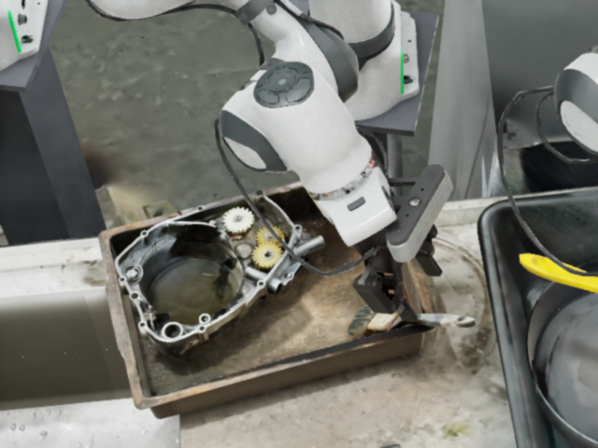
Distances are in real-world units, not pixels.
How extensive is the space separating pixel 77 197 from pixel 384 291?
37.63 inches

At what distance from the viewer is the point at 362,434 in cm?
167.1

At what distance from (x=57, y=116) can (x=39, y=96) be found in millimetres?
91

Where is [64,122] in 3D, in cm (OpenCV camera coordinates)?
(-40.2, -17.3, 229.2)

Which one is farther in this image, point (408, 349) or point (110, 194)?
point (110, 194)

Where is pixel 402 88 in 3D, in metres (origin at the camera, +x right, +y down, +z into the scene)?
(0.146, -0.193, 1.902)

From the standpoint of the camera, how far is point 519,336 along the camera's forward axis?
1655 mm

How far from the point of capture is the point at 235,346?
175.3 centimetres

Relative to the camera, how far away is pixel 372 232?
1460 millimetres

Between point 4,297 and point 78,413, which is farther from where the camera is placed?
point 78,413

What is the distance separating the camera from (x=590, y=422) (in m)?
1.651

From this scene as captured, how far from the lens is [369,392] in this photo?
1706 mm

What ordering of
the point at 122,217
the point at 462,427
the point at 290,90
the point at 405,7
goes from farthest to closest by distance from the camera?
1. the point at 405,7
2. the point at 122,217
3. the point at 462,427
4. the point at 290,90

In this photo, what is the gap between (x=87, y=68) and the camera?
10.977 feet

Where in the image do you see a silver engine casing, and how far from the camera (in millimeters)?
(240, 268), 1779 millimeters

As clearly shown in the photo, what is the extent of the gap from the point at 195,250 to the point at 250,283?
0.120 m

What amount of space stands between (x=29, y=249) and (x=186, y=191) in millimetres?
1223

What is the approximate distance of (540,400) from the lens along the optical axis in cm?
164.0
